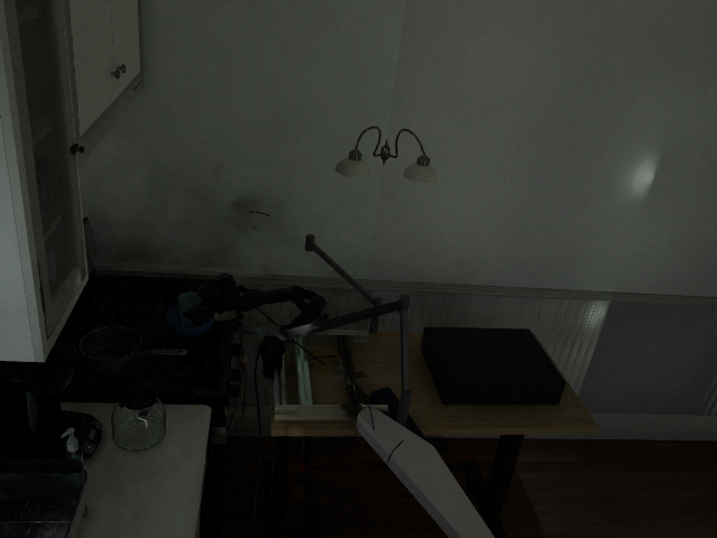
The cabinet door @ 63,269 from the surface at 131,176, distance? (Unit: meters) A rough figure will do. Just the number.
1.1

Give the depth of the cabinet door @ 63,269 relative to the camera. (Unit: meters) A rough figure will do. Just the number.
1.5

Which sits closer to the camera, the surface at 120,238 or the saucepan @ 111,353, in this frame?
saucepan @ 111,353

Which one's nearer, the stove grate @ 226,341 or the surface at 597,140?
stove grate @ 226,341

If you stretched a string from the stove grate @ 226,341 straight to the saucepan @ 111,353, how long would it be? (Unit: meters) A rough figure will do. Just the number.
0.4

